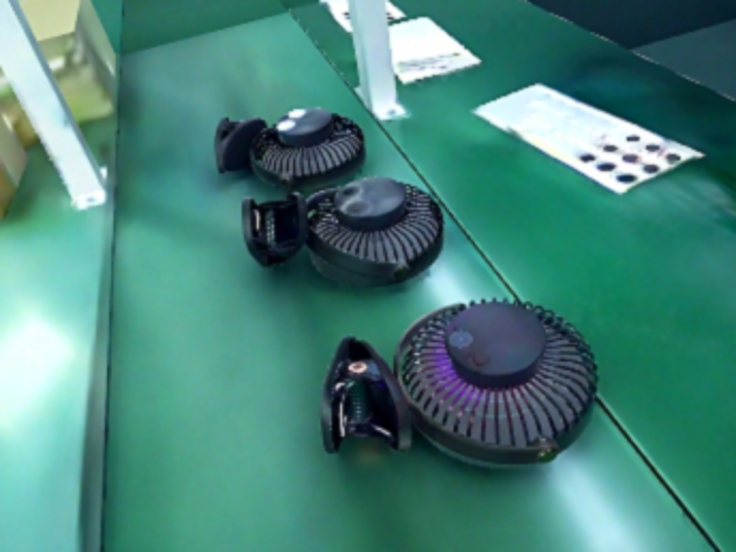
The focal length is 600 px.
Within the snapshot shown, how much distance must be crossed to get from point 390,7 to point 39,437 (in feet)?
3.588

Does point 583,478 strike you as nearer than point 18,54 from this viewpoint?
Yes

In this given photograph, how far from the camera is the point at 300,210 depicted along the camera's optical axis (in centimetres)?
57.4

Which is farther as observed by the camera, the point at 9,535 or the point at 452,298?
the point at 452,298

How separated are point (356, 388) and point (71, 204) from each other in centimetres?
58.6

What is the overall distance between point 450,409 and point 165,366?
0.290 m

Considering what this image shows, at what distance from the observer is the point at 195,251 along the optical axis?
2.346 ft

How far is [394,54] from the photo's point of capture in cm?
106.8

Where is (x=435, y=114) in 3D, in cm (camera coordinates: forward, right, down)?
(88.0, 9.7, -23.3)

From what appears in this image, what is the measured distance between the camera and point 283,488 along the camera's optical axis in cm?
45.6

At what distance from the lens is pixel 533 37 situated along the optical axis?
41.14 inches

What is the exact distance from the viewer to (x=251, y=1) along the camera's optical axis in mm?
1526

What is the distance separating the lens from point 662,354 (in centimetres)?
49.5

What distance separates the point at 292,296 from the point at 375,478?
234 mm

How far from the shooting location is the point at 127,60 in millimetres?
1311

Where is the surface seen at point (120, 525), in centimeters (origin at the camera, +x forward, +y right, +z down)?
(45.1, -18.8, 19.0)
